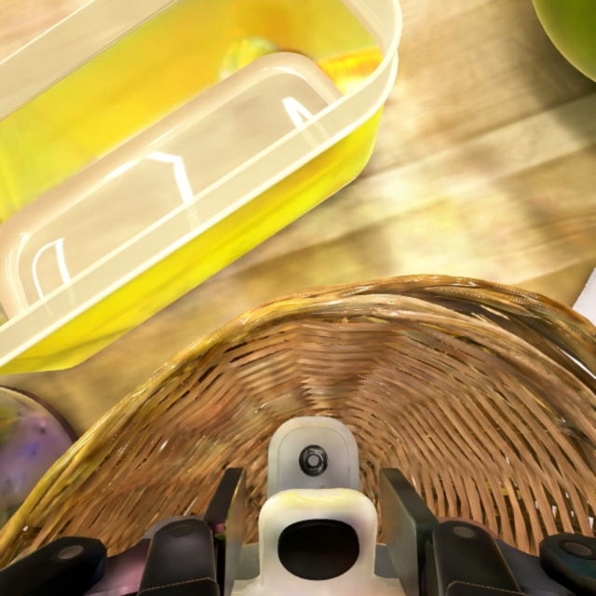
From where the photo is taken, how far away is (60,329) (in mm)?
134

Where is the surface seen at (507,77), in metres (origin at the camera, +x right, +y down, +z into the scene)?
(0.113, -0.119, 0.181)

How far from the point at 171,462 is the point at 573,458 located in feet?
0.386

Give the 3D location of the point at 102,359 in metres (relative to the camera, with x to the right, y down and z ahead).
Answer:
(-0.106, 0.034, 0.183)

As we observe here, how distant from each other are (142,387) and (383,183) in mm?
152

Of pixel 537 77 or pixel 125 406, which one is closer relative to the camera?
pixel 125 406

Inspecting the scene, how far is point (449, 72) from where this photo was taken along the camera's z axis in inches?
7.36

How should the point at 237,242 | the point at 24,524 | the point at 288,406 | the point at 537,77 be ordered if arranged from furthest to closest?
the point at 537,77 → the point at 237,242 → the point at 288,406 → the point at 24,524

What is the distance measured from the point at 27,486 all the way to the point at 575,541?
0.181 metres

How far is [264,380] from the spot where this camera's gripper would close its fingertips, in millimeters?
43

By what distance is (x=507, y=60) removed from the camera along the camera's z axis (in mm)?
183

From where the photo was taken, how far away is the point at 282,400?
0.408 ft

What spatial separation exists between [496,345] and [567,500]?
0.193 feet

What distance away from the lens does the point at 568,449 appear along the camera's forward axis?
8.8 centimetres

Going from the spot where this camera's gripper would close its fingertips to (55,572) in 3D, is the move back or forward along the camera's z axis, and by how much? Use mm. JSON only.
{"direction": "back", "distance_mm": 56}

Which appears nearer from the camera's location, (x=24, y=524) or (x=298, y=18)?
(x=24, y=524)

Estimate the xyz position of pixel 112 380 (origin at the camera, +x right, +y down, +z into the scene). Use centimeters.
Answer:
(-9.9, 4.4, 17.9)

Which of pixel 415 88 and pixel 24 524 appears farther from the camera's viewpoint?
pixel 415 88

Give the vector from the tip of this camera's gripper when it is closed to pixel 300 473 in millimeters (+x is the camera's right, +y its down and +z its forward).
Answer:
(-4, -7, 2)

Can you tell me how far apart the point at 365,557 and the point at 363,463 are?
0.137ft

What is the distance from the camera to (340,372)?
113 mm

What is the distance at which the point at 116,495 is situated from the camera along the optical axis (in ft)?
0.334

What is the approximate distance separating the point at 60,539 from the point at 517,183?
21.4 centimetres

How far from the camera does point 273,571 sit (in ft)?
0.297

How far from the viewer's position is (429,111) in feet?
0.603

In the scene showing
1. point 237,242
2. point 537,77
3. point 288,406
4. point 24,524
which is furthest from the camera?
point 537,77

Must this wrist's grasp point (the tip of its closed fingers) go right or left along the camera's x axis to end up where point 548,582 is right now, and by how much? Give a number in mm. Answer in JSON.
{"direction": "right", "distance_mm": 41}
